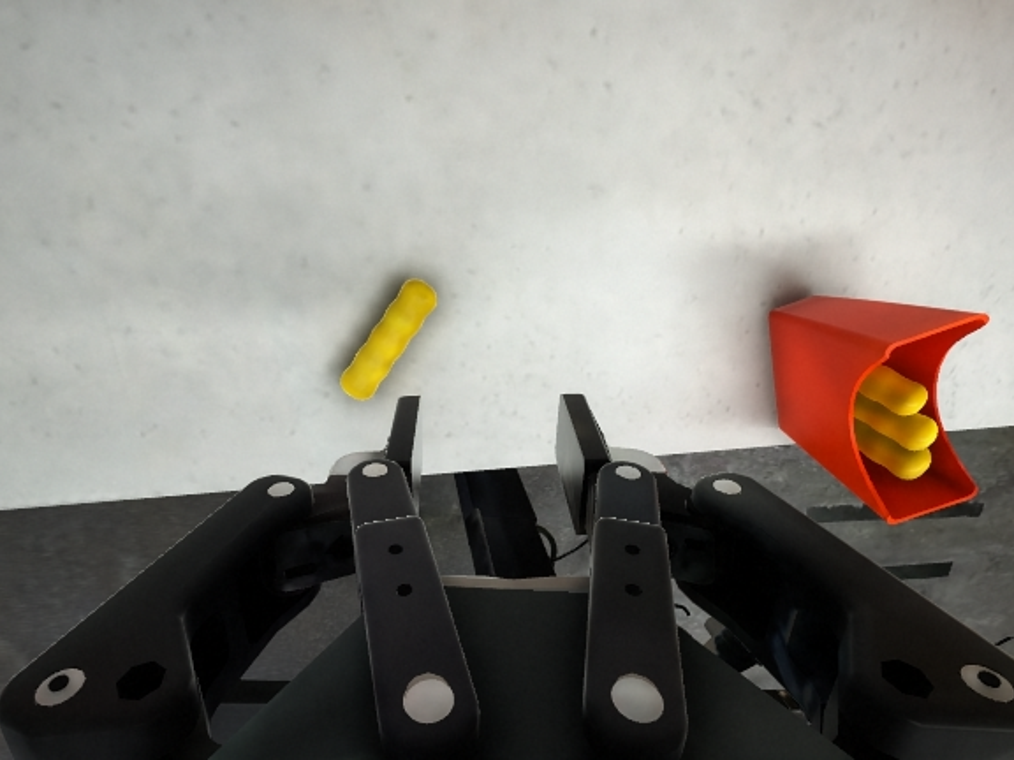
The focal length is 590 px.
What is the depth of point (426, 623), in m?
0.081
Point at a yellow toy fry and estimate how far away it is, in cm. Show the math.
Location: (356, 377)
Edges: (350, 395), (427, 283)
Size in the image = √((427 − 350)² + (395 − 283)²) = 136 px
Physical size ≈ 5.4 cm
Distance from the camera = focal length × physical size / size in the image = 590 × 5.4 / 136 = 23.4 cm
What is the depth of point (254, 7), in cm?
18.9
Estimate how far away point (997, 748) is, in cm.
7.3
